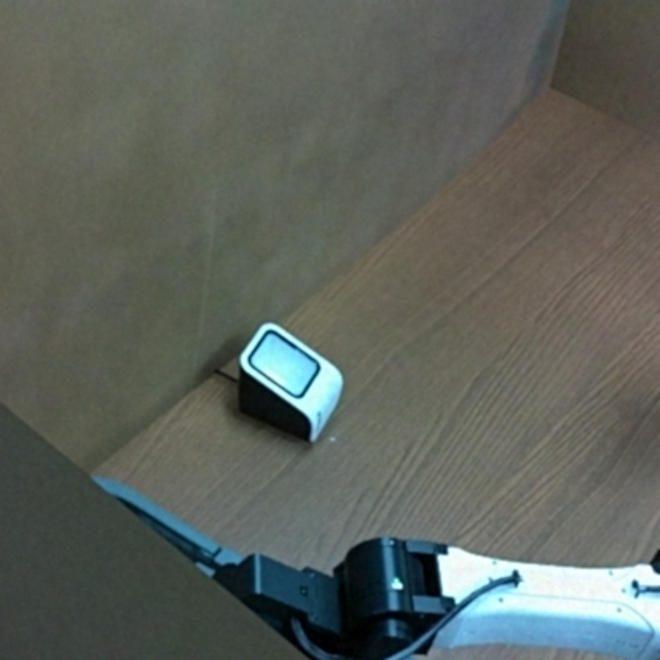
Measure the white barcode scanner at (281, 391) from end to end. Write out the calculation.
Real size ≈ 10.2 cm
Endpoints: (263, 422), (308, 349)
Apparent size = √((308 - 263)² + (422 - 349)²) = 86 px
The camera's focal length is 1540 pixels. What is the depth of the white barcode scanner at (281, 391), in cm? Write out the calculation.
Distance from the camera = focal length × real size / apparent size = 1540 × 10.2 / 86 = 182.7 cm
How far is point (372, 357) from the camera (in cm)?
193.9
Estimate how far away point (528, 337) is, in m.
1.995
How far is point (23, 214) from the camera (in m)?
1.407
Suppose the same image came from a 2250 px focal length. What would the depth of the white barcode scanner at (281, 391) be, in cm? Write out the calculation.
Distance from the camera = focal length × real size / apparent size = 2250 × 10.2 / 86 = 266.9 cm
